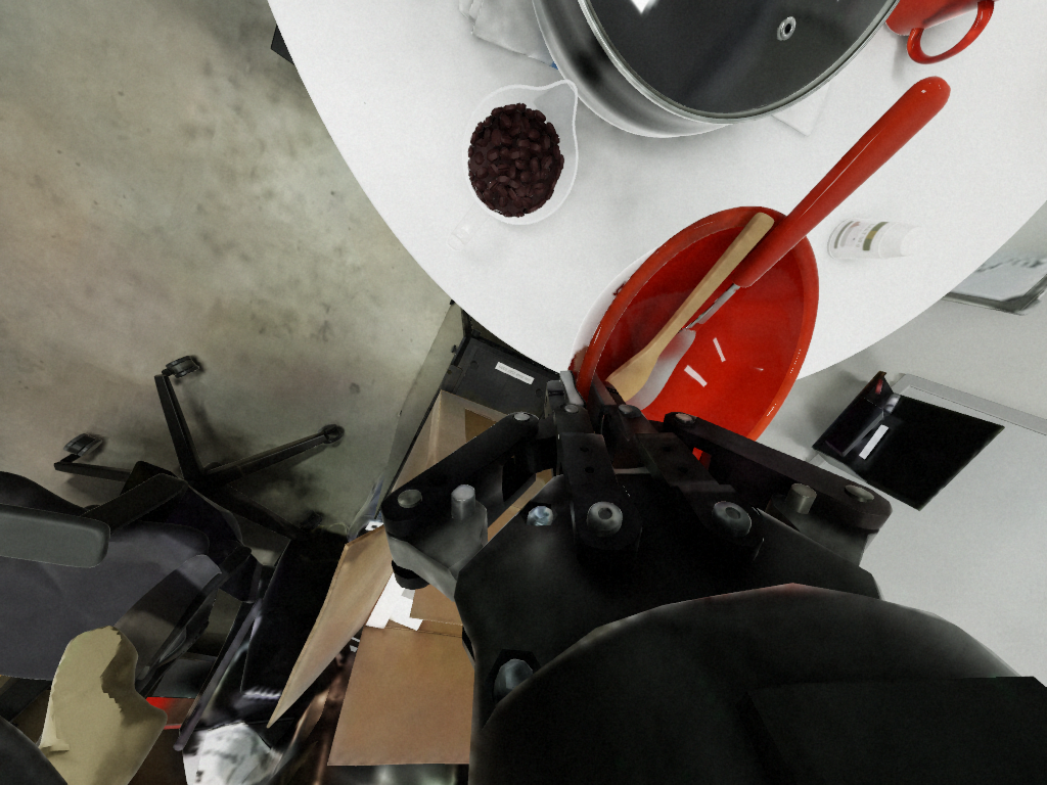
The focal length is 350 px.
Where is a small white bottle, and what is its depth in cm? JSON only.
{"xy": [901, 238], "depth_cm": 34.5}
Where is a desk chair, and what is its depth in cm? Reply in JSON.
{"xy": [106, 587], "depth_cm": 72.7}
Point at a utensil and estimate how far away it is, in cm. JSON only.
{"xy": [857, 165], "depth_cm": 13.1}
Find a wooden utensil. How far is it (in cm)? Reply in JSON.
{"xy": [731, 258], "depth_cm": 15.5}
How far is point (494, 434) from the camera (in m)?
0.110
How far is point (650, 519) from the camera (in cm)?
8.1
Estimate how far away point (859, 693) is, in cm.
2.8
